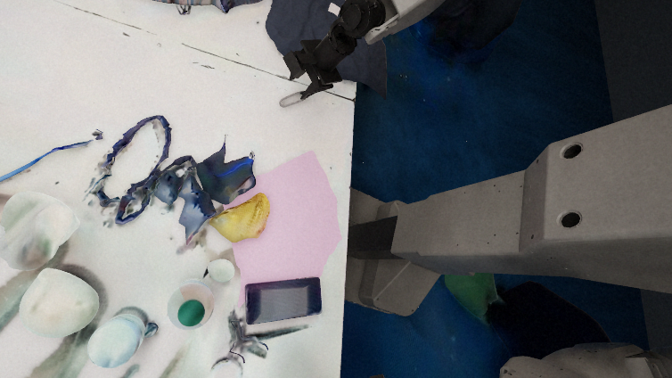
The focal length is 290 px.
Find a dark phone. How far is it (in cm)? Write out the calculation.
Pixel: (272, 305)
Endpoints: (245, 304), (321, 296)
Apparent span = sqrt((321 - 245)^2 + (304 - 296)^2) = 76 px
Actual span ≈ 17.1 cm
Depth = focal length * actual span / apparent span = 290 * 17.1 / 76 = 65.2 cm
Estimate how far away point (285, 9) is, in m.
0.74
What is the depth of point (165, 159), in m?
0.58
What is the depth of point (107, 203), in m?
0.53
